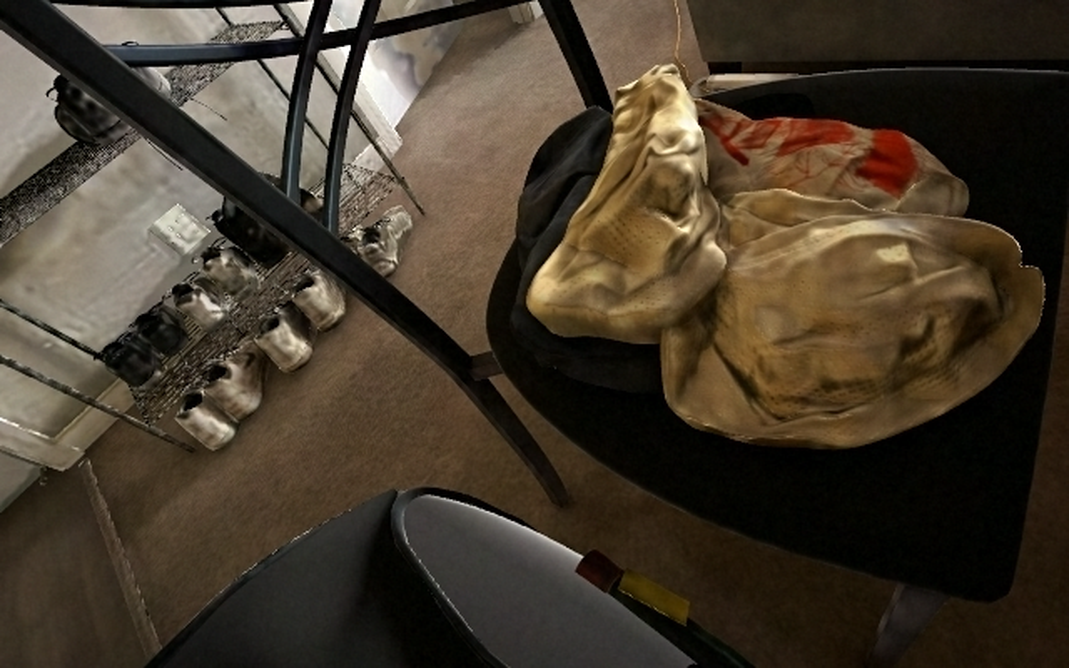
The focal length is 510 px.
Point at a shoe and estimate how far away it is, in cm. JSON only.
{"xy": [393, 226], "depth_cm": 147.8}
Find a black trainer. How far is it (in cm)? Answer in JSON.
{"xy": [167, 328], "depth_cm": 136.9}
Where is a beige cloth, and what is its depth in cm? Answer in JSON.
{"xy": [812, 304], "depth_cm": 29.2}
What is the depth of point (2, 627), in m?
1.231
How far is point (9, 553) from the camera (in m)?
1.391
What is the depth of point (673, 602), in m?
0.389
